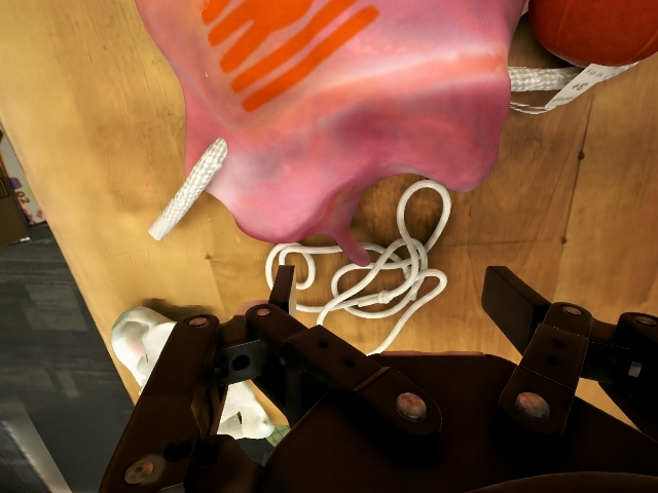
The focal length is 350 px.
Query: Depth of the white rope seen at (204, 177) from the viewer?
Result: 23.6 centimeters.
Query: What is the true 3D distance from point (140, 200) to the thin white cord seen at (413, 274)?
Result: 24.1 centimeters.
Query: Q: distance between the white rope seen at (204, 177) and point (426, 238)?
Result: 18.1 centimeters.
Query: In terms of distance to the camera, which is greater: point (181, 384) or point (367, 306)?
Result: Point (367, 306).
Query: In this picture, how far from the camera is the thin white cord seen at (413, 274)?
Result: 27.0 centimeters.
